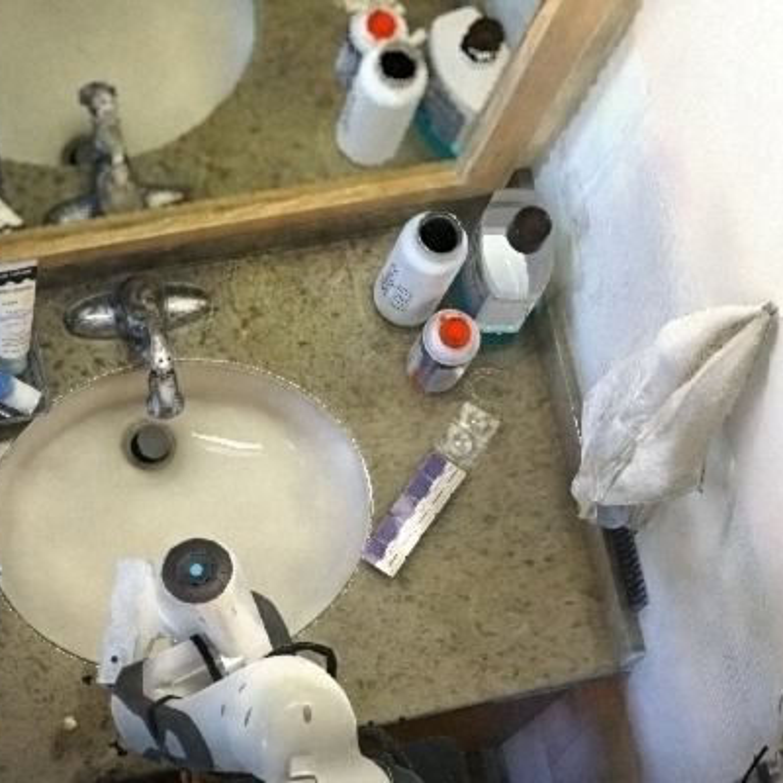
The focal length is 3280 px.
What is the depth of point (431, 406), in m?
3.69
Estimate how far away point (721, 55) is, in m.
2.99
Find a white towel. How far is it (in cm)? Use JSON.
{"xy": [646, 421], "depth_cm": 320.3}
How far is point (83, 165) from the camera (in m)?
3.29
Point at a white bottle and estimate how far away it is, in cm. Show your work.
Position in the image: (421, 237)
Edge pixels: (391, 253), (449, 284)
Span in pixels = sqrt((449 - 391)^2 + (284 - 253)^2) = 66 px
Actual span ≈ 7.1 cm
Distance = focal length * actual span / span in pixels = 3280 * 7.1 / 66 = 352.8 cm
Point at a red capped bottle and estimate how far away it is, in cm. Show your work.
Position in the image: (431, 365)
Edge pixels: (418, 335), (467, 367)
Span in pixels = sqrt((467 - 418)^2 + (367 - 335)^2) = 59 px
Actual span ≈ 6.5 cm
Distance = focal length * actual span / span in pixels = 3280 * 6.5 / 59 = 361.4 cm
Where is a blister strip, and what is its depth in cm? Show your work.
Position in the image: (396, 539)
Edge pixels: (375, 565), (449, 462)
Span in pixels = sqrt((449 - 375)^2 + (565 - 462)^2) = 127 px
Actual span ≈ 14.5 cm
Distance = focal length * actual span / span in pixels = 3280 * 14.5 / 127 = 374.5 cm
